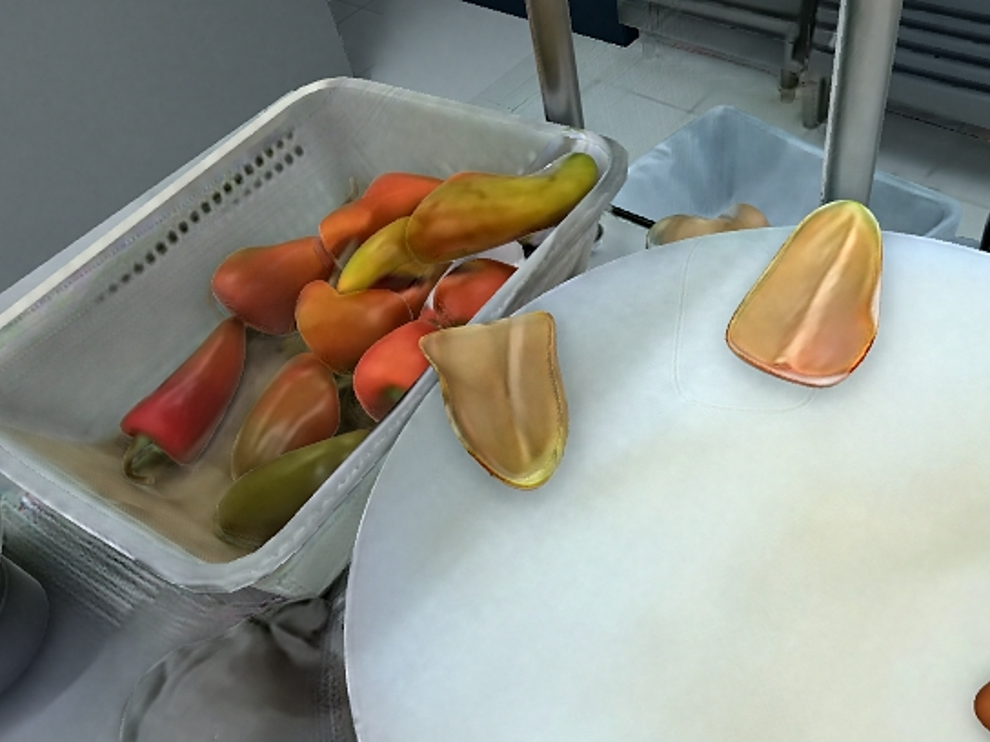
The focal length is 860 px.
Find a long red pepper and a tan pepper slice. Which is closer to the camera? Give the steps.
Long red pepper: pixel (186, 410), depth ≈ 54.4 cm
Tan pepper slice: pixel (528, 430), depth ≈ 37.8 cm
Comparison: 37.8 < 54.4
Answer: tan pepper slice
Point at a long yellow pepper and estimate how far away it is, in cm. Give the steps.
Position in the image: (530, 204)
Edges: (406, 234), (598, 170)
Size in pixels = √((598 − 406)² + (234 − 170)²) = 202 px
Actual size ≈ 12.8 cm
Depth = focal length × actual size / size in pixels = 860 × 12.8 / 202 = 54.5 cm
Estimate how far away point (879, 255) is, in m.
0.395
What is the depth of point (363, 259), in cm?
54.6
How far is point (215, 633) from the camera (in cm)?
48.1
